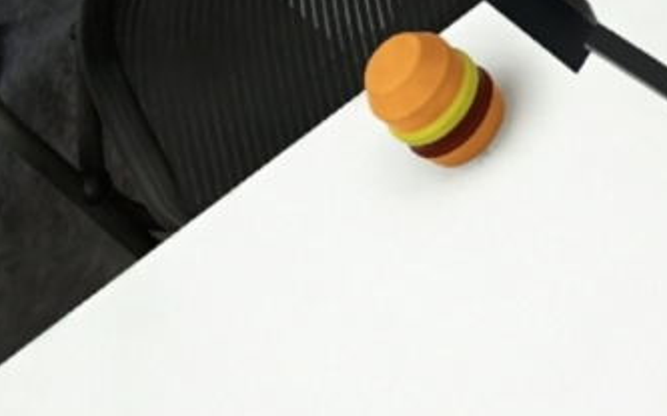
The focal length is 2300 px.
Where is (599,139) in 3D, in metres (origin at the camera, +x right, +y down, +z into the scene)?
(0.124, -0.032, 1.064)

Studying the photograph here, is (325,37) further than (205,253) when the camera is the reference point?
Yes

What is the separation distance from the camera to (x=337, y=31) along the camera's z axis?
189.6cm

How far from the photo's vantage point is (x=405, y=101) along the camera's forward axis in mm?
1087

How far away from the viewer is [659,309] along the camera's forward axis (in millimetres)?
983

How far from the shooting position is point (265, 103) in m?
1.909

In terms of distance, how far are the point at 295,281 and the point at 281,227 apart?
0.042 m

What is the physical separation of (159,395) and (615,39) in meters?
0.539

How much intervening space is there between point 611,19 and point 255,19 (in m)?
0.884

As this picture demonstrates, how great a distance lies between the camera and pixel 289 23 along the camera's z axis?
193.4 centimetres

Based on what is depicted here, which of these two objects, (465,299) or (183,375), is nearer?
(465,299)

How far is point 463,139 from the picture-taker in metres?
1.103

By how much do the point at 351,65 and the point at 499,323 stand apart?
84.6 centimetres

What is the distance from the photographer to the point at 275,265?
118.1cm

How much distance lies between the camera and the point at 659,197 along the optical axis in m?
1.018

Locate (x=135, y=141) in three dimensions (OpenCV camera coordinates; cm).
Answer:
(-16.7, -5.6, 194.2)

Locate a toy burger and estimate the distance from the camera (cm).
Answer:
[425,91], 108.4 cm

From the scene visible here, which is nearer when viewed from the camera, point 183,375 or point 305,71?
point 183,375
